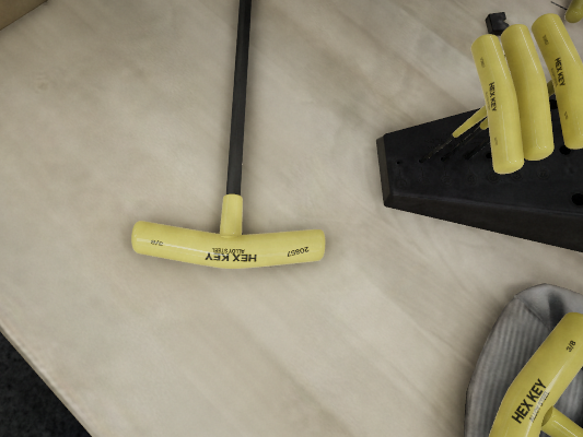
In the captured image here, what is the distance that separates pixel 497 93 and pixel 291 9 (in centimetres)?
21.9

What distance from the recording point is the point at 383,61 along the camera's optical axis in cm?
37.1

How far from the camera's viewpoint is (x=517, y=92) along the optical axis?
233 mm

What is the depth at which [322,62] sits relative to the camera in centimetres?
36.5

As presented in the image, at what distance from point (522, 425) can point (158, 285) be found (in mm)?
235

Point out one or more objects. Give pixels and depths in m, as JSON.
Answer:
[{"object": "thickest small hex key", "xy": [582, 113], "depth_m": 0.219}, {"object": "thinnest small hex key", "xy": [502, 94], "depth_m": 0.229}]

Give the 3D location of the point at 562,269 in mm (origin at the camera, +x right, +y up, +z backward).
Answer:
(200, -38, -326)

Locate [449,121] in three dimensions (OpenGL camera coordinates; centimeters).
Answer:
(11.8, 7.3, -33.0)

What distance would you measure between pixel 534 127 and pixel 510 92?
0.023 metres

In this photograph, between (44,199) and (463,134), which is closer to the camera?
(44,199)

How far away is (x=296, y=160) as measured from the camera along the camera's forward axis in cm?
33.4

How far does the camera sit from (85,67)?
34.2cm

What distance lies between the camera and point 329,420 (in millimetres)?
277

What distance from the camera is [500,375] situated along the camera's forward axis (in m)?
0.277

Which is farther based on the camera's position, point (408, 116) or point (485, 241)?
point (408, 116)

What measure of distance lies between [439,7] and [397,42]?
59 mm

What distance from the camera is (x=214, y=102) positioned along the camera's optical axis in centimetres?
34.3

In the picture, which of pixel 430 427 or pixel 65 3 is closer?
pixel 430 427
